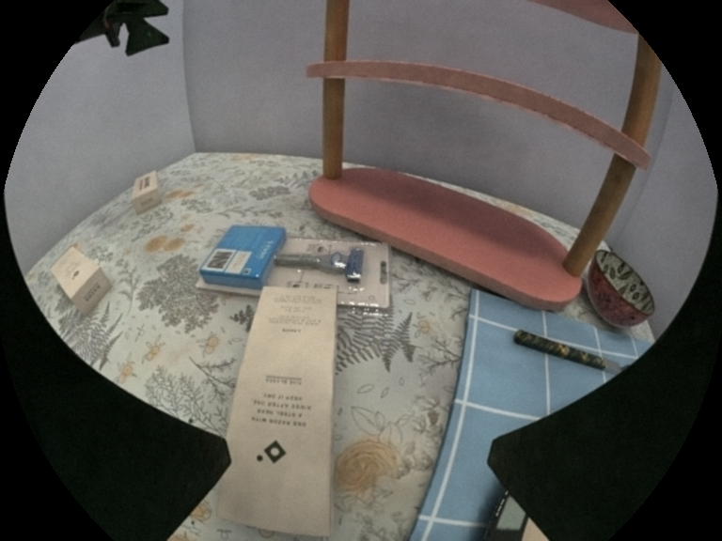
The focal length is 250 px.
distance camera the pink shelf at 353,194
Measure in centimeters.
32 centimetres
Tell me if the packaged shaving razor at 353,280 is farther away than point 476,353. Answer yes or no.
yes
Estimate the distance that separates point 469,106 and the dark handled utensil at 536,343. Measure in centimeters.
40 centimetres
